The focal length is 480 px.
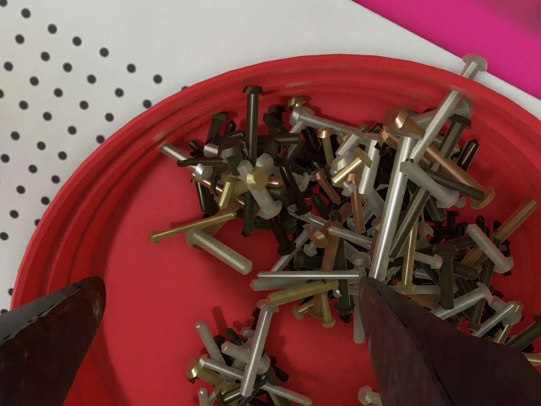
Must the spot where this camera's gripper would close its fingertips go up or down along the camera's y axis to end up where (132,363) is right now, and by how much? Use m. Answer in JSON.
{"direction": "down", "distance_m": 0.028}

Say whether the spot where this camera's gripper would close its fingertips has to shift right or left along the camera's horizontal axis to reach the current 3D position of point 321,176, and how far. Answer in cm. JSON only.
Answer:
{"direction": "right", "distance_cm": 1.9}

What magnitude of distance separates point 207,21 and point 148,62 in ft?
0.055

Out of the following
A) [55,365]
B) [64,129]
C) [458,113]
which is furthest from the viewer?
[64,129]

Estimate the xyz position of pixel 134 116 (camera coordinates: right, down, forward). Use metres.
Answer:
(-0.033, -0.021, 0.116)

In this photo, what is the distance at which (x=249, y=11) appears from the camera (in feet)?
0.359

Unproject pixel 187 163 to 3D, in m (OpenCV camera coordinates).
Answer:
(-0.018, -0.009, 0.104)

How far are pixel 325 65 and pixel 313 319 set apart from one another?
7.1 cm

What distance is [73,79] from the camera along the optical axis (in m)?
0.114

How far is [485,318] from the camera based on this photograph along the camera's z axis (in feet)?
0.413

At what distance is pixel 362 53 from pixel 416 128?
0.029 meters

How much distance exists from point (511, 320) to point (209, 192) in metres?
0.082

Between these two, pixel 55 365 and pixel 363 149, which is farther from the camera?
pixel 363 149

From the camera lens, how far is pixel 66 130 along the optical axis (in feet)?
0.384

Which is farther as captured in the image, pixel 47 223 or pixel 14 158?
pixel 14 158

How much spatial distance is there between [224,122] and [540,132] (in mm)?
66

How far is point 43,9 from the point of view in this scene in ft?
0.358

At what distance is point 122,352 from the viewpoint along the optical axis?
0.132 metres

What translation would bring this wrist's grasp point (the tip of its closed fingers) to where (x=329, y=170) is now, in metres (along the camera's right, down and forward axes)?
(0.021, -0.024, 0.018)

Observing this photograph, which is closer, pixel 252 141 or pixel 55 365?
pixel 55 365

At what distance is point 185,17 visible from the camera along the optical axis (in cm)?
11.0

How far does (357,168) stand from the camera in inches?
3.82

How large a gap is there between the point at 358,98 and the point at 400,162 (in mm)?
24

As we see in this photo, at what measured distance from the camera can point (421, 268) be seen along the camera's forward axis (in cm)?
11.2

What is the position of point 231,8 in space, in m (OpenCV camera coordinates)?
(-0.009, -0.044, 0.109)

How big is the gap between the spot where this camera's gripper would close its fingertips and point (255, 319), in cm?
3.8

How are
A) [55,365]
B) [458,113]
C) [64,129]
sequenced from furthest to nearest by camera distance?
1. [64,129]
2. [458,113]
3. [55,365]
